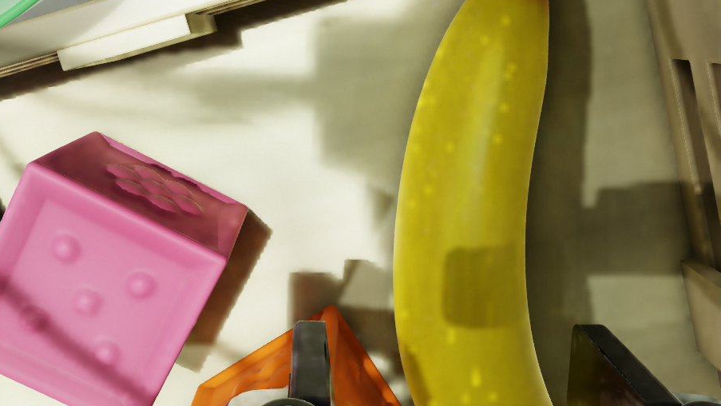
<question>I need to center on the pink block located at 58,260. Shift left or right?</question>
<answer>To center on the pink block located at 58,260, the arm must translate left.</answer>
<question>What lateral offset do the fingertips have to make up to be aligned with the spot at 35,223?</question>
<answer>To be in line with the spot at 35,223, the fingertips should slide 9.9 cm to the left.</answer>
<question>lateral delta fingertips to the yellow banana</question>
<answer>To be in line with the yellow banana, the fingertips should slide 0.8 cm to the right.</answer>
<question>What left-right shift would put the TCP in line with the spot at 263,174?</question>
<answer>Measured sideways from the fingers, the position of the spot at 263,174 is 4.5 cm to the left.</answer>
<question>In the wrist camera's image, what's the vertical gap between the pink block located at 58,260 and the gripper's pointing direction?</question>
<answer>In the end effector frame, the vertical misalignment between the approach axis and the pink block located at 58,260 is 1.6 cm up.</answer>
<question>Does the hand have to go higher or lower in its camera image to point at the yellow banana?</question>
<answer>Judging by the wrist camera, the tool tip reaches alignment with the yellow banana by moving up.</answer>
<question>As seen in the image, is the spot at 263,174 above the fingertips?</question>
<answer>Yes.</answer>
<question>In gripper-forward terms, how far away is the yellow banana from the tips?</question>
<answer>The forward distance from the fingertips along the gripper's pointing direction to the yellow banana is 3.5 cm.</answer>
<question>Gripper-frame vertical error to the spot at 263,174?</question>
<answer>In the eye-in-hand camera, the up/down gap between the gripper's aim and the spot at 263,174 is 2.7 cm up.</answer>
